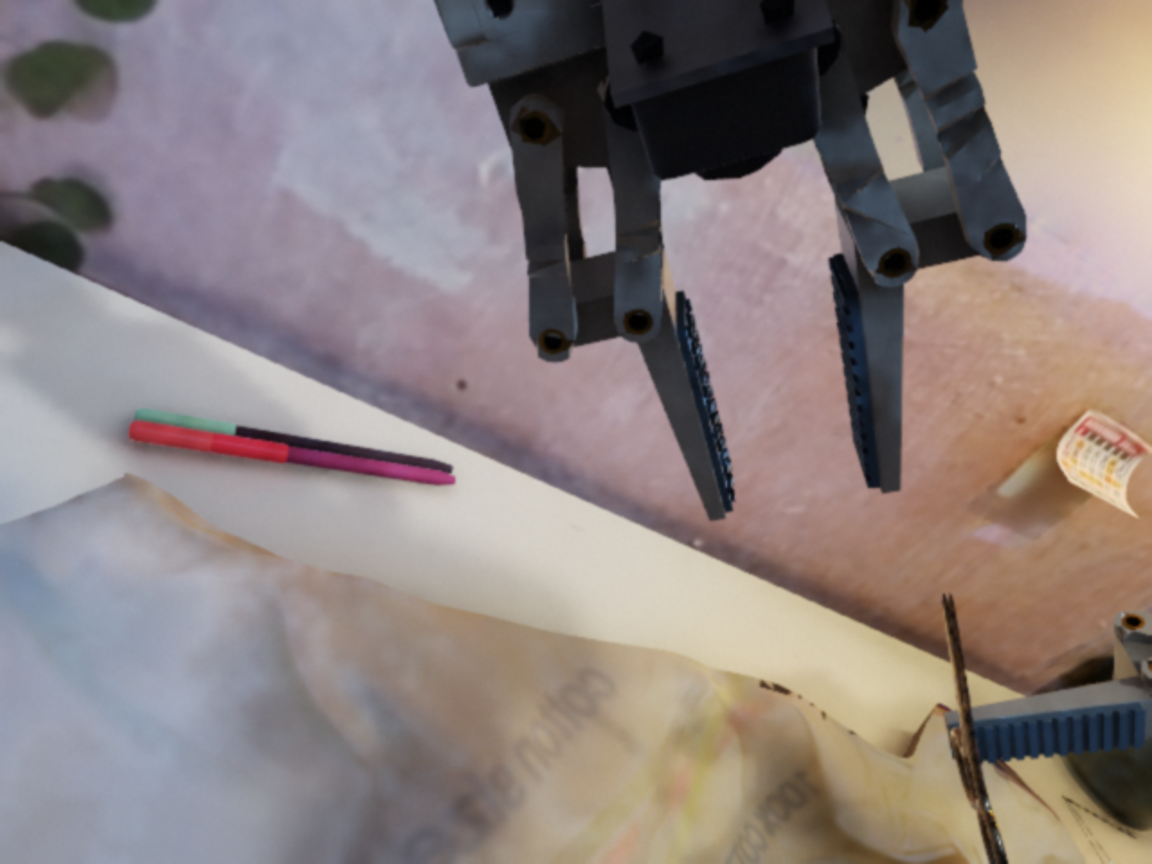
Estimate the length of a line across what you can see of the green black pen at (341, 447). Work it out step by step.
True size ~ 16.4 cm
Endpoints: (135, 413), (453, 466)
Size in the image = sqrt((453 - 135)**2 + (466 - 413)**2) = 322 px
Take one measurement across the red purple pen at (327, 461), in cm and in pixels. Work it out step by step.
True size ~ 16.5 cm
Endpoints: (129, 429), (454, 482)
Size in the image = sqrt((454 - 129)**2 + (482 - 429)**2) = 329 px
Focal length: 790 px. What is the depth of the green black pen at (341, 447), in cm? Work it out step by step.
Distance from the camera = focal length * true size / size in the image = 790 * 16.4 / 322 = 40.2 cm
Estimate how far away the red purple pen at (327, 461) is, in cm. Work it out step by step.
Distance from the camera = focal length * true size / size in the image = 790 * 16.5 / 329 = 39.6 cm
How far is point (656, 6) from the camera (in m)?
0.104
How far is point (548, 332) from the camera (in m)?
0.164
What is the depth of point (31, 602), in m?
0.252
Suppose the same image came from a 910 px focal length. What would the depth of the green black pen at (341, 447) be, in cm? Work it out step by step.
Distance from the camera = focal length * true size / size in the image = 910 * 16.4 / 322 = 46.3 cm
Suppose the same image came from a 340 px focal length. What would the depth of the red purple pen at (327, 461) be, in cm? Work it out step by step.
Distance from the camera = focal length * true size / size in the image = 340 * 16.5 / 329 = 17.1 cm
